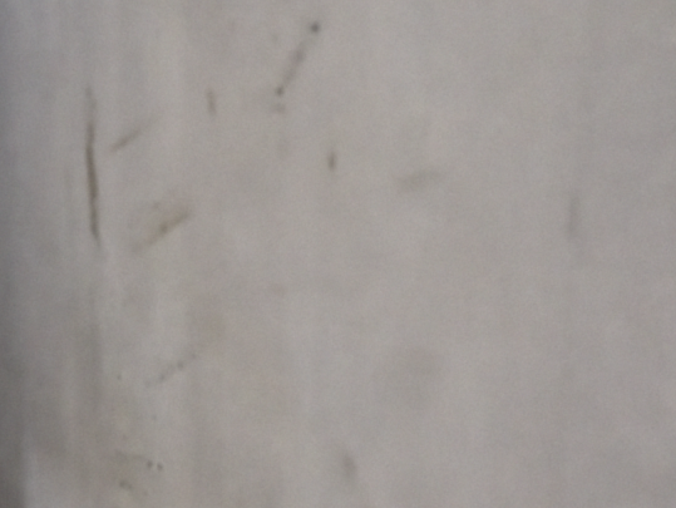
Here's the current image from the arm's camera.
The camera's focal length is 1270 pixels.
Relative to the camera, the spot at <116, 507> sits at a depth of 0.306 m.
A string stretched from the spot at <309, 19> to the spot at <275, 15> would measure 0.009 m.
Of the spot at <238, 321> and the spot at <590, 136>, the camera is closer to the spot at <590, 136>.
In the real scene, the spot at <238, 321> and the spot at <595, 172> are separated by 0.091 m, point to point.
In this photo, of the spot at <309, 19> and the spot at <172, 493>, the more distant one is the spot at <172, 493>.
